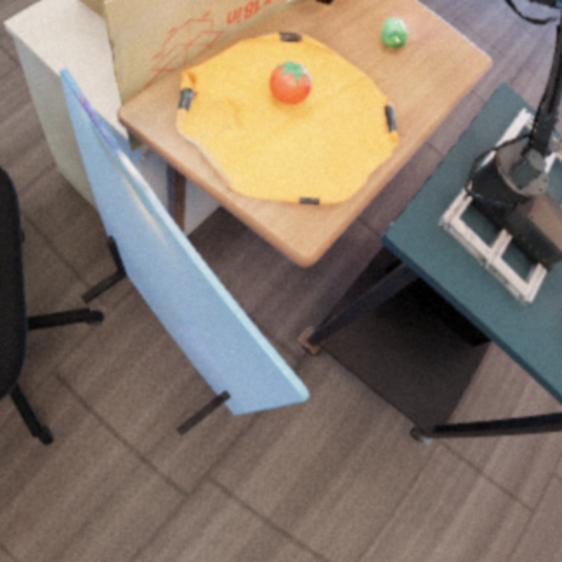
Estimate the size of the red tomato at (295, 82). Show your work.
Real span ≈ 6.0 cm
Edge pixels: (268, 82), (312, 82)
Span in the image = 312 - 268 = 44 px
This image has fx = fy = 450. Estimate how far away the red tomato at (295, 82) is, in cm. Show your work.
Distance = focal length × real span / span in the image = 450 × 6.0 / 44 = 61.4 cm
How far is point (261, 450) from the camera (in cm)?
112.9
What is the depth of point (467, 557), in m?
1.14
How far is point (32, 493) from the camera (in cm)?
89.7
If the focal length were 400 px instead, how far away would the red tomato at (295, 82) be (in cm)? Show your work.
Distance = focal length × real span / span in the image = 400 × 6.0 / 44 = 54.5 cm
